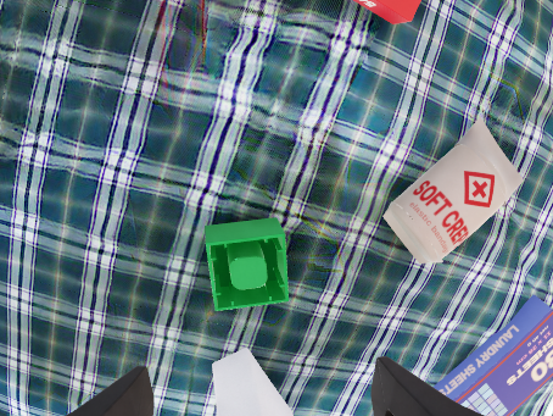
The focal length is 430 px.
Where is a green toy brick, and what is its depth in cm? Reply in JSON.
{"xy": [260, 256], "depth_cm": 17.0}
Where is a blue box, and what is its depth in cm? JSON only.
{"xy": [485, 376], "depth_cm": 22.2}
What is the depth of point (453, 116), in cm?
18.9
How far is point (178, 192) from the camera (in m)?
0.184
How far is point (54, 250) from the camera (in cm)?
18.3
